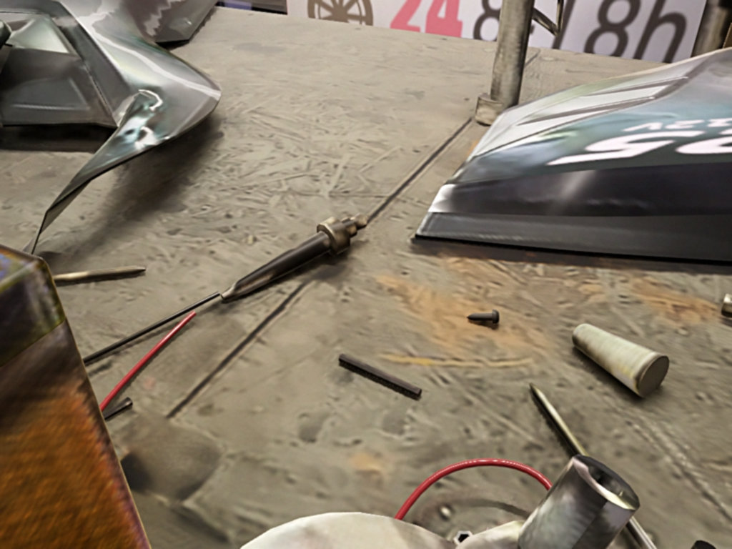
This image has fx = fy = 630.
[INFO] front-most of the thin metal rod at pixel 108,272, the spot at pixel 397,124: The thin metal rod at pixel 108,272.
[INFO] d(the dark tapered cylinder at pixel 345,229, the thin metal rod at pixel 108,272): 13.0 cm.
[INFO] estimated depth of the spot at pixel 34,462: 12.9 cm.
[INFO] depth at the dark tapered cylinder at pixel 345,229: 34.9 cm.
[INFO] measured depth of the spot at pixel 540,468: 24.0 cm.
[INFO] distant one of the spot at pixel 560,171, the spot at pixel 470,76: The spot at pixel 470,76.
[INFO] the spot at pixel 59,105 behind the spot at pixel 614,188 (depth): 11.6 cm.
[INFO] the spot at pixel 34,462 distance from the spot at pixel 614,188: 32.3 cm.
